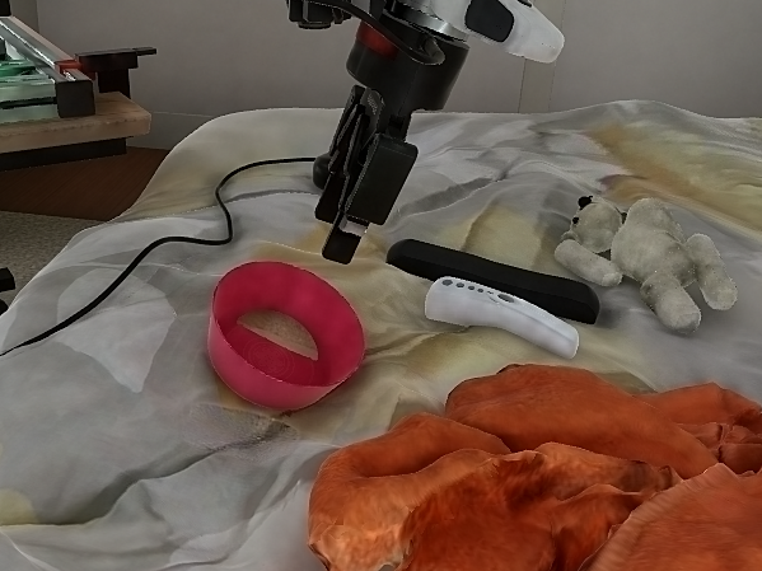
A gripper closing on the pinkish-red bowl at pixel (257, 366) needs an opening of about 0.118 m.
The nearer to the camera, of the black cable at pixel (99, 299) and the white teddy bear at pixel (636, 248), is the black cable.
